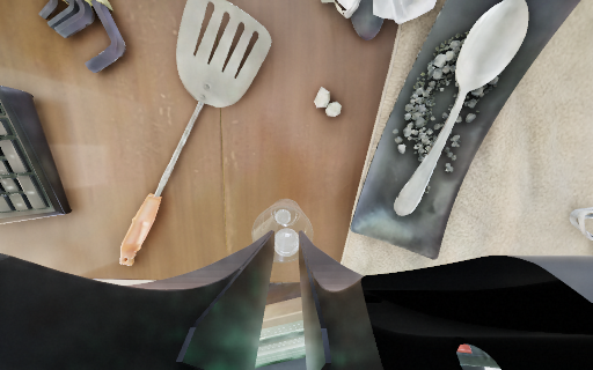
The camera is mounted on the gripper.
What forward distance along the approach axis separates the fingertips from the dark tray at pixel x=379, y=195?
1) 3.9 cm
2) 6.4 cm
2
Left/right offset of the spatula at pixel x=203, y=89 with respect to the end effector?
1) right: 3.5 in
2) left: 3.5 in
2
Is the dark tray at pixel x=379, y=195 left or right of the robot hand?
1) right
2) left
1
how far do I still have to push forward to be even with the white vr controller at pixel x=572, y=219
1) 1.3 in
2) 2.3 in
2
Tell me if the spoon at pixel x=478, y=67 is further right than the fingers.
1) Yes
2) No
1
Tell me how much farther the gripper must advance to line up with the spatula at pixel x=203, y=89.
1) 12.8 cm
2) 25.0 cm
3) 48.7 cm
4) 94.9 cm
1
